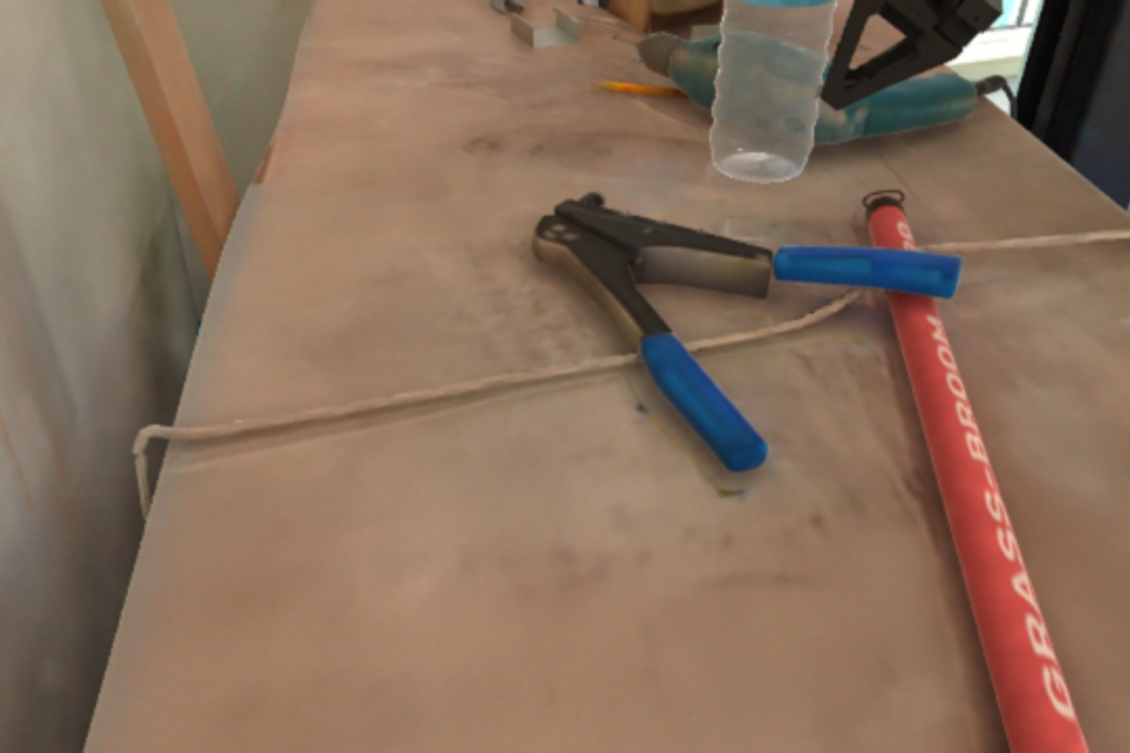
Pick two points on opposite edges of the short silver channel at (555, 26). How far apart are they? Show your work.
Actual size ≈ 6.8 cm
Opposite edges: (513, 32), (579, 23)
Size in pixels = √((579 - 513)² + (32 - 23)²) = 67 px
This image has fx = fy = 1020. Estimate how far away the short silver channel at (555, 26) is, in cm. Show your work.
Depth = focal length × actual size / size in pixels = 1020 × 6.8 / 67 = 103.5 cm
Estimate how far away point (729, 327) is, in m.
0.588
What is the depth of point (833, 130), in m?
0.746
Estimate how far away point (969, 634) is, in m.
0.405
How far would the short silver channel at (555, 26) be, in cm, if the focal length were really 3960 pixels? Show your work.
Depth = focal length × actual size / size in pixels = 3960 × 6.8 / 67 = 401.9 cm
